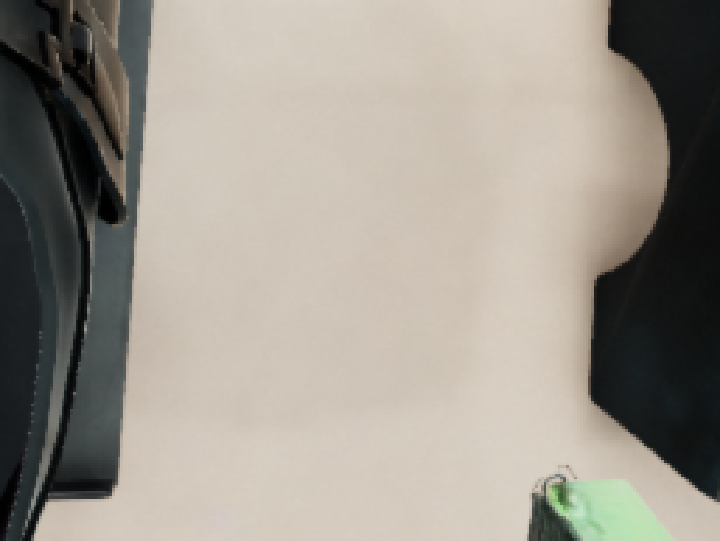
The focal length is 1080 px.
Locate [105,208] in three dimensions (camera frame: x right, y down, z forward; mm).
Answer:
(-48, -11, 200)

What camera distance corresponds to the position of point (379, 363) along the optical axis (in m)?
0.372

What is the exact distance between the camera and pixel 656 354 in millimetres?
371

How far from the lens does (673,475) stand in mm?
419

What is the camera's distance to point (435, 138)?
0.370 m

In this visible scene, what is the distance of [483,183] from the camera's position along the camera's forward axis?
14.89 inches

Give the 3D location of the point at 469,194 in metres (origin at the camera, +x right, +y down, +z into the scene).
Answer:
(0.036, -0.026, 0.377)

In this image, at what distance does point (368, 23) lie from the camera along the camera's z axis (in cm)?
35.6

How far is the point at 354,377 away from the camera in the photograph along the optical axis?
14.55 inches

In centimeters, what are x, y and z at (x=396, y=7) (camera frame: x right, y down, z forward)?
(1.2, -8.8, 35.9)

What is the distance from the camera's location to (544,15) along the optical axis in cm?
37.9

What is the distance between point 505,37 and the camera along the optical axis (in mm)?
375
